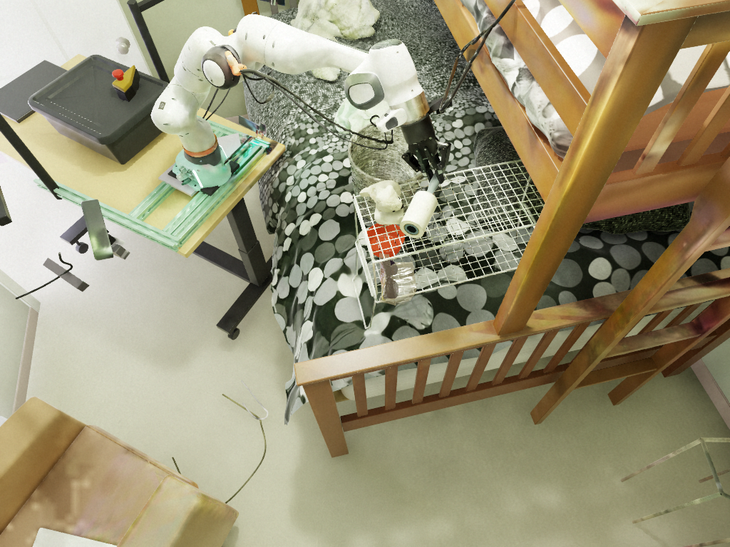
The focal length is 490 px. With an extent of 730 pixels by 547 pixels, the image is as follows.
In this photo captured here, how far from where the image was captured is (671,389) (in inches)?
86.85

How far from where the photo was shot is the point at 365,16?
225.2cm

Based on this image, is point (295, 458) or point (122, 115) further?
point (295, 458)

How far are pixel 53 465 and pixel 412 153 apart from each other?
158.2cm

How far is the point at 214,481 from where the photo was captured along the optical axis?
2049 millimetres

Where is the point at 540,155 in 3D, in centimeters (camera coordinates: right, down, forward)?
(34.3, -23.1, 96.6)

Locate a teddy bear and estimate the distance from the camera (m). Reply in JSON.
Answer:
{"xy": [388, 208], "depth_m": 1.242}

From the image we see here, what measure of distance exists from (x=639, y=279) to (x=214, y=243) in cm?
204.5

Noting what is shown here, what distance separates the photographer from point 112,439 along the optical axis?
1730 millimetres

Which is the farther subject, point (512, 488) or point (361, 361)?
point (512, 488)

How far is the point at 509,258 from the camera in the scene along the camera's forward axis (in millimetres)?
1657

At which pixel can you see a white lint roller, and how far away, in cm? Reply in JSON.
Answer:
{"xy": [420, 209], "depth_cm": 117.0}

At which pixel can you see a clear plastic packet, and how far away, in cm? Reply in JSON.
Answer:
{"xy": [403, 290], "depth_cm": 140.0}

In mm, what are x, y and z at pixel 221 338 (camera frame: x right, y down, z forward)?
(-697, 316, 2398)

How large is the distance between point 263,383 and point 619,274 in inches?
60.55

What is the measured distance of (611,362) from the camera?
1854 millimetres

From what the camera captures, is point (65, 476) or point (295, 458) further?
point (295, 458)

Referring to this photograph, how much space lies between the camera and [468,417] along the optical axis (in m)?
2.163

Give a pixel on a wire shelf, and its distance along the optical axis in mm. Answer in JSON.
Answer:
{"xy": [366, 237], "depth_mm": 1282}

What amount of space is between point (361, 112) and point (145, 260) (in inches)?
57.63

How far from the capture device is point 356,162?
1.707 metres
